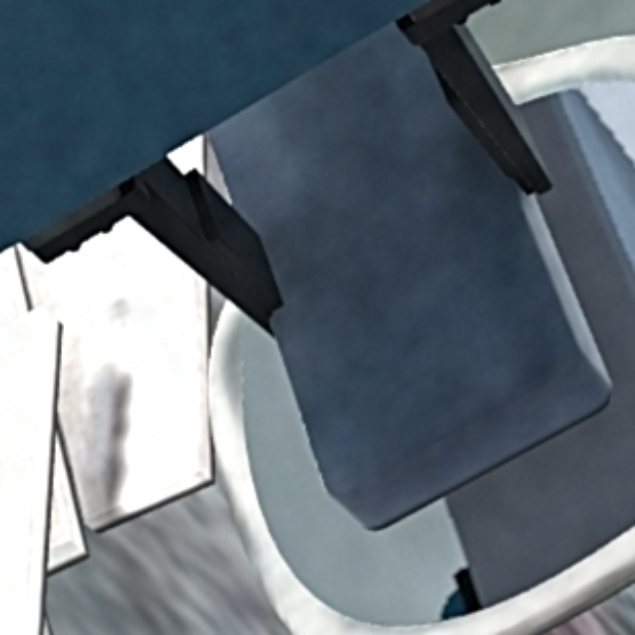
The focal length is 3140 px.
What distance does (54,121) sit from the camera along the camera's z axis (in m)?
0.624

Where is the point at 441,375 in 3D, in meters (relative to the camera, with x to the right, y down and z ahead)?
(0.027, 0.013, 0.674)

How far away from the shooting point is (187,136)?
638 millimetres

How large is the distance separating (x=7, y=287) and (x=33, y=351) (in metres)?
0.036

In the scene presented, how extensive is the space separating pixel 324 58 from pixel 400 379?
8.3 centimetres

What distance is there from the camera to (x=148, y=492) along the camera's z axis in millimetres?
771

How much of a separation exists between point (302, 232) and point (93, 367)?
0.350 feet

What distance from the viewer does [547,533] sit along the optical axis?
0.710m

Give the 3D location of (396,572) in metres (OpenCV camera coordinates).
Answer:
(0.018, 0.059, 0.724)

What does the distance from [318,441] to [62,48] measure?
0.386 ft

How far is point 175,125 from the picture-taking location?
2.082ft

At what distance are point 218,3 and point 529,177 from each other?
11.0 centimetres

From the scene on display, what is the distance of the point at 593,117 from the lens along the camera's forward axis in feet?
2.501

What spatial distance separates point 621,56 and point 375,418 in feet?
0.458

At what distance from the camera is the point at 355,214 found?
708 mm

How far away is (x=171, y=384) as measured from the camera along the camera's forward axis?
785 mm

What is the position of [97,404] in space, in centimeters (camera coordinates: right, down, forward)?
(-5.6, 2.2, 79.3)

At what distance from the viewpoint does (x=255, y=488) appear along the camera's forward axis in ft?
2.480
